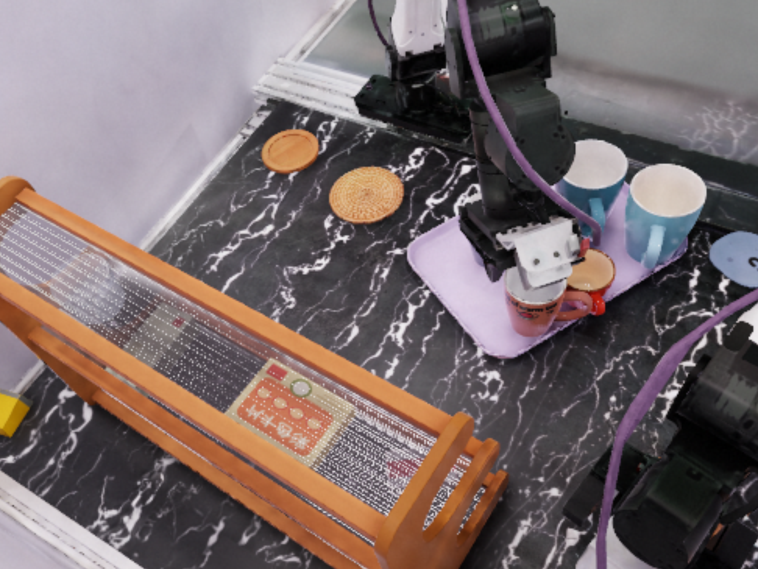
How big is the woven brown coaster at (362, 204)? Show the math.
Physical span ≈ 10.9 cm
Edge pixels: (329, 195), (403, 195)
Span in pixels = 403 − 329 = 74 px
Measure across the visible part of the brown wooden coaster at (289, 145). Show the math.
Physical span ≈ 8.9 cm
Edge pixels: (262, 151), (317, 151)
Span in pixels = 317 − 262 = 55 px
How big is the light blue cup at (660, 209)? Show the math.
Physical span ≈ 12.2 cm
Edge pixels: (638, 261), (679, 165)
Span in pixels = √((679 − 638)² + (261 − 165)²) = 104 px
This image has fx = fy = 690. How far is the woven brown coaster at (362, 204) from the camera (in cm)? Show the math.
Depth = focal length × physical span ÷ span in pixels = 690 × 10.9 ÷ 74 = 101.6 cm
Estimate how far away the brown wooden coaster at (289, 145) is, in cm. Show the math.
Depth = focal length × physical span ÷ span in pixels = 690 × 8.9 ÷ 55 = 111.7 cm
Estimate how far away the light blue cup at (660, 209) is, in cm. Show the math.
Depth = focal length × physical span ÷ span in pixels = 690 × 12.2 ÷ 104 = 80.9 cm
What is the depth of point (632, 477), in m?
0.644
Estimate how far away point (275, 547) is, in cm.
74.4
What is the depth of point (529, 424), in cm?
77.8
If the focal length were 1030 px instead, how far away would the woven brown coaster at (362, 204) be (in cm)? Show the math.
Depth = focal length × physical span ÷ span in pixels = 1030 × 10.9 ÷ 74 = 151.7 cm
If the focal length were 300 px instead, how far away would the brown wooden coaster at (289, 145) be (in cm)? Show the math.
Depth = focal length × physical span ÷ span in pixels = 300 × 8.9 ÷ 55 = 48.5 cm
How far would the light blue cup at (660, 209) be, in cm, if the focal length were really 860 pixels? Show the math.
Depth = focal length × physical span ÷ span in pixels = 860 × 12.2 ÷ 104 = 100.9 cm
